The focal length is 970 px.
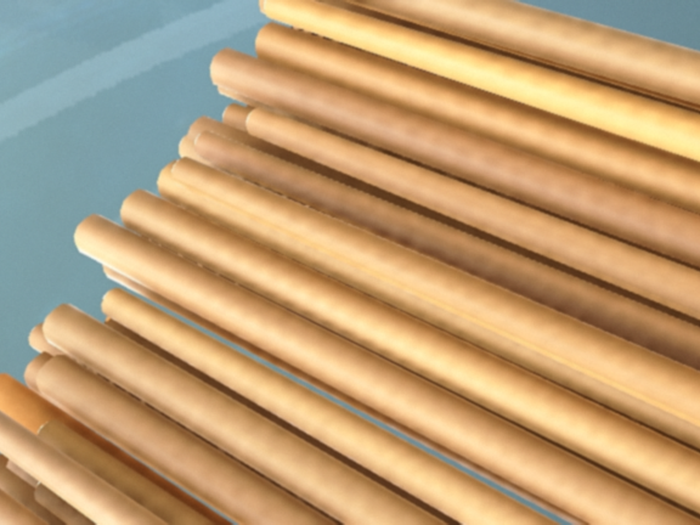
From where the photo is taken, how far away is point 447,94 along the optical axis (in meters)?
0.161

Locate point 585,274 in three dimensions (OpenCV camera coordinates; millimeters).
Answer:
(36, 2, 149)

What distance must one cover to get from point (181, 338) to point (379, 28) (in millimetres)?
61

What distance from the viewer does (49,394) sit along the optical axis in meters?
0.160

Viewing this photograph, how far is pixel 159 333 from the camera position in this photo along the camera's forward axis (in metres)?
0.158

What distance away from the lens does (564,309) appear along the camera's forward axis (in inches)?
5.55

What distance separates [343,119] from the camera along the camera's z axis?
16.6 centimetres

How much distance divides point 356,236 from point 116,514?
0.175ft

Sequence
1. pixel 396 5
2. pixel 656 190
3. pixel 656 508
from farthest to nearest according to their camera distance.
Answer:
pixel 396 5
pixel 656 190
pixel 656 508

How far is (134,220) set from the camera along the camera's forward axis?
169 mm

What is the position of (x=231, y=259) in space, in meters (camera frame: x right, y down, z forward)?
(-0.019, -0.001, 0.159)

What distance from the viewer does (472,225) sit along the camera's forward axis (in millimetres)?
153

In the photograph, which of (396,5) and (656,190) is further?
(396,5)

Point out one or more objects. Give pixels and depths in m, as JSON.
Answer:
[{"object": "thin wooden stick", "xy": [688, 474], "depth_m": 0.125}, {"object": "chopstick", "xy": [24, 441], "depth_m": 0.147}]

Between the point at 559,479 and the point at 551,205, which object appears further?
the point at 551,205

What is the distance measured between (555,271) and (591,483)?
31 millimetres

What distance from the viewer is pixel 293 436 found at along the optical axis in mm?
144

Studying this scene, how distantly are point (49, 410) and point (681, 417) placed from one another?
4.03 inches
